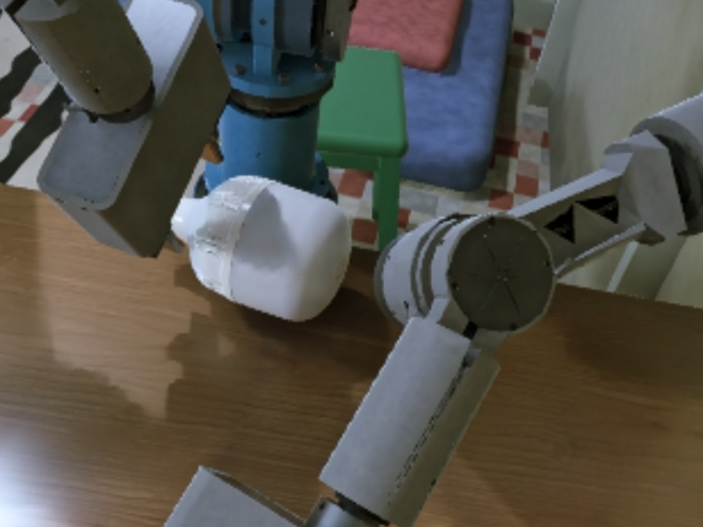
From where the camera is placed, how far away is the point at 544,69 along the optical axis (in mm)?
2261

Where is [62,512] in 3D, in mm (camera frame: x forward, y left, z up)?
(513, 177, -154)

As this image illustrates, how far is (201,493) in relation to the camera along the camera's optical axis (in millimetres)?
350

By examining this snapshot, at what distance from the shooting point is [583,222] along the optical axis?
1.422 ft

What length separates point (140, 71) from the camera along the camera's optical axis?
1.436ft

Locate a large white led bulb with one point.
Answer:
(261, 231)

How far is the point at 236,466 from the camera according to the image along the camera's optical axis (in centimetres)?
54.7

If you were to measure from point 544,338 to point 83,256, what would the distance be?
374mm

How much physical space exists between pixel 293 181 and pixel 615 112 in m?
0.902

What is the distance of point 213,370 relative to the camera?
1.975 feet

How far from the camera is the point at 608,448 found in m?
0.588

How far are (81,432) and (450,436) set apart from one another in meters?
0.304

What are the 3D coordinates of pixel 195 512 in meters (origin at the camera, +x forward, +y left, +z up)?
(0.348, 0.065, -0.105)

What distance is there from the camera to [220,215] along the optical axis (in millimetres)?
591
